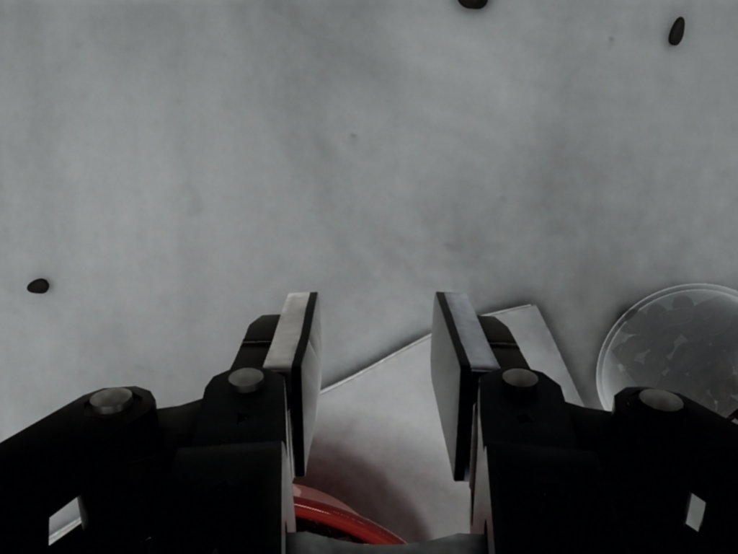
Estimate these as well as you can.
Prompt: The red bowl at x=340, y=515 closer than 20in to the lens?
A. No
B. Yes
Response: B

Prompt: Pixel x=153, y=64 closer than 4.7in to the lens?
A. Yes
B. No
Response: B

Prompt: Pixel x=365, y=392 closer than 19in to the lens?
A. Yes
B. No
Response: A

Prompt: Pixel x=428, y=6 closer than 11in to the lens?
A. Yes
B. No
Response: A

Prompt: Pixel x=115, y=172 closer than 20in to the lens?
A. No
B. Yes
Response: B

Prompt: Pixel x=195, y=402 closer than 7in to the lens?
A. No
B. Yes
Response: B

